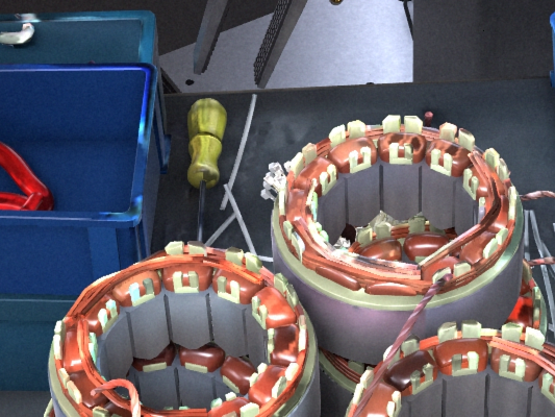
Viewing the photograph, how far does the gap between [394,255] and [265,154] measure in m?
0.401

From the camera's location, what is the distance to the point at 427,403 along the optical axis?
0.828 m

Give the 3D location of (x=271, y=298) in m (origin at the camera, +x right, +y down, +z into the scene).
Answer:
(-0.003, 0.041, 0.851)

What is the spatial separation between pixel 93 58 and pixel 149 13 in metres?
0.055

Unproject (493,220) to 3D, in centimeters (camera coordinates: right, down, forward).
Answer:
(10.0, 0.6, 87.5)

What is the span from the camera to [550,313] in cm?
122.0

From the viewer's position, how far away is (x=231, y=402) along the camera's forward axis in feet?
2.651

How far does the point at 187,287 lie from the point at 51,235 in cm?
23.9

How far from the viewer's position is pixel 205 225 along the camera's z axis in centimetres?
129.3

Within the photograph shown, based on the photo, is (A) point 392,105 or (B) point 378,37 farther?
(B) point 378,37

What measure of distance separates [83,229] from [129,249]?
2.9cm

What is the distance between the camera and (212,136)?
1.326 m

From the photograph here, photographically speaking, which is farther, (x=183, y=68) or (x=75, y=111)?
(x=183, y=68)

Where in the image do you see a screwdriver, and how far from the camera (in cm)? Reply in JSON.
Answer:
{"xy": [203, 176], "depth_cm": 130.4}

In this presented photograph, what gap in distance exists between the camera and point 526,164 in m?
1.322

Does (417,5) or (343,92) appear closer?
(343,92)

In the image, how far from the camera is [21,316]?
3.708 ft

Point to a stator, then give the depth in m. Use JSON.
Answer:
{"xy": [83, 372], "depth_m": 0.825}

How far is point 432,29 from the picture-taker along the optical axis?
6.404 feet
